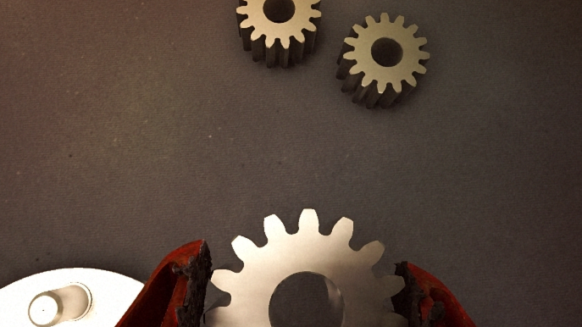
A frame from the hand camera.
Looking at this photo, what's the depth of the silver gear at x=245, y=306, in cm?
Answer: 8.5
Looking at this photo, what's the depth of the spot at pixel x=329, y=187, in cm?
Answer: 21.3
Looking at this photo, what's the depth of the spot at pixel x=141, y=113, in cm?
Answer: 21.5
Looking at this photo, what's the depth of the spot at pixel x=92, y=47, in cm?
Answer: 22.1
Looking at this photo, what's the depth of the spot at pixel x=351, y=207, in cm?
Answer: 21.1
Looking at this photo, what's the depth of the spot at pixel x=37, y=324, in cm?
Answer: 16.3
